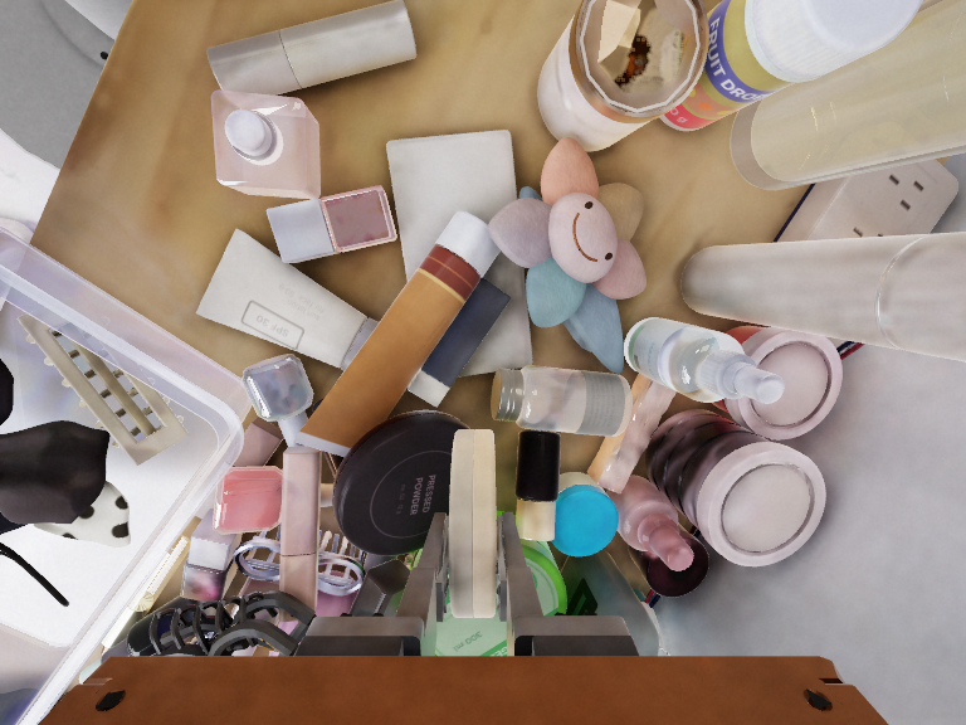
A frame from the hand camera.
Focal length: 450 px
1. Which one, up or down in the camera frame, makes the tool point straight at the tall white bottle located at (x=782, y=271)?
up
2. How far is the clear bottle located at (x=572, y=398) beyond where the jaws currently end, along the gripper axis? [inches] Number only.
3.5
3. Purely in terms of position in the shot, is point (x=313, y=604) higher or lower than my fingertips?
Lower.
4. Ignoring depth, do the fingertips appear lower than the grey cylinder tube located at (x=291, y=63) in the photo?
Yes.
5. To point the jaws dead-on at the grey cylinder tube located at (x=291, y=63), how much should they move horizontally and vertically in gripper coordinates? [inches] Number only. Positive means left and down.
(+3.5, -7.9)
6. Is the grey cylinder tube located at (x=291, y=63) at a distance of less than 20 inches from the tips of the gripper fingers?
Yes.
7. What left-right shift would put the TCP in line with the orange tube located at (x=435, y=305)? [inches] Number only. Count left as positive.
+0.8
